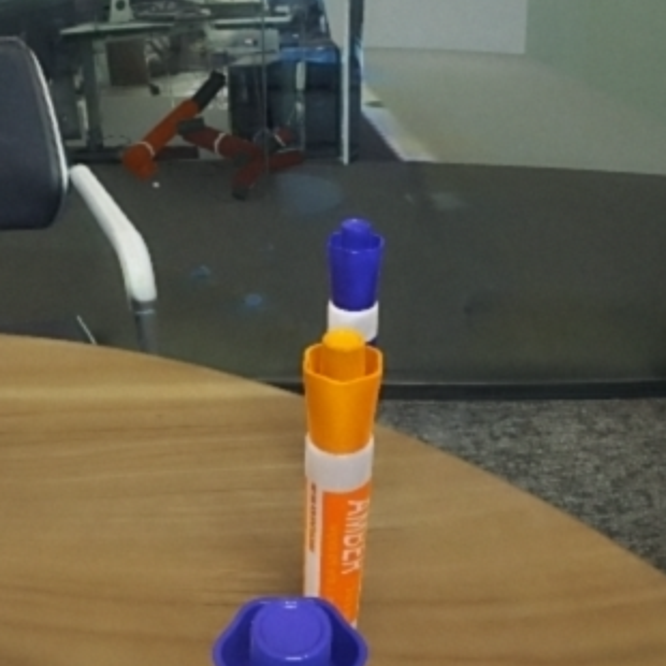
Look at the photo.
- Do you think the orange marker @ column 327, row 557 or point column 447, row 585 is closer to the camera?
- the orange marker @ column 327, row 557
- What's the distance between point column 381, row 538 and the orange marker @ column 327, row 557 in meters?
- 0.082m
- Point column 119, row 636 to point column 273, row 512, how far in meters?
- 0.083m
- point column 41, row 140 or point column 273, row 512 nearer to camera
- point column 273, row 512
